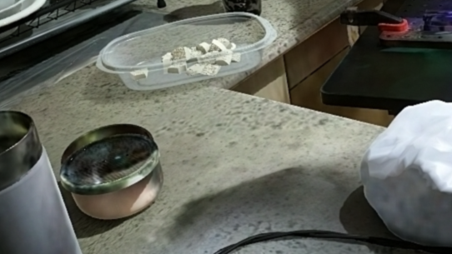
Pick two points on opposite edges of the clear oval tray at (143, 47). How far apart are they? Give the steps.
Physical size: about 25.4 cm
Edges: (100, 69), (276, 32)
Size in pixels = sqrt((276 - 100)^2 + (69 - 32)^2) = 180 px
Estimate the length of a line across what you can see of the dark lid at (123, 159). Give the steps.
Physical size: about 10.0 cm
Edges: (61, 180), (158, 148)
Size in pixels = sqrt((158 - 61)^2 + (180 - 148)^2) = 102 px
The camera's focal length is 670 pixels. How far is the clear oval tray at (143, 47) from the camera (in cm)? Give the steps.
Distance = focal length * physical size / size in pixels = 670 * 25.4 / 180 = 94.5 cm
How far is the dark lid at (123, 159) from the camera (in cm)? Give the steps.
Distance = focal length * physical size / size in pixels = 670 * 10.0 / 102 = 65.7 cm
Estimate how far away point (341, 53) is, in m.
1.236
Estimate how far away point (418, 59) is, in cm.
93.7
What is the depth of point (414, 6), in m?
1.090
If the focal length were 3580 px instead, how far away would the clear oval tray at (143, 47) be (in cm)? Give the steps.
Distance = focal length * physical size / size in pixels = 3580 * 25.4 / 180 = 505.2 cm
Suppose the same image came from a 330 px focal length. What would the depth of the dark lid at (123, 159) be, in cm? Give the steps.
Distance = focal length * physical size / size in pixels = 330 * 10.0 / 102 = 32.4 cm
